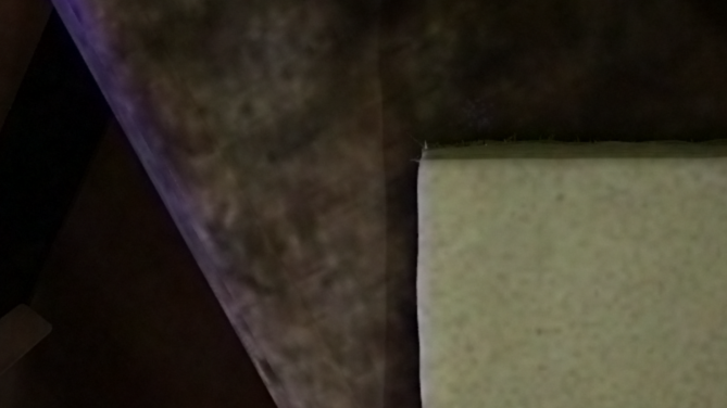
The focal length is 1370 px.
Input: closer one? the sponge near (657, 347) / the point at (50, 369)
Reply in plain English.
Output: That's the sponge near (657, 347).
Input: closer to camera: the point at (76, 271) or the point at (107, 16)? Reply in plain English.
Output: The closer one is the point at (107, 16).
Input: What's the camera's distance to the point at (509, 237)? Reply in plain English.
Output: Somewhere near 0.196 m.
Input: Would you say the point at (123, 78) or the point at (146, 306) is farther from the camera? Reply in plain English.
Output: Looks like the point at (146, 306).
Input: Where along the depth axis is the point at (538, 10), counting from the camera? Reply in plain English.
Output: Its depth is about 0.213 m.
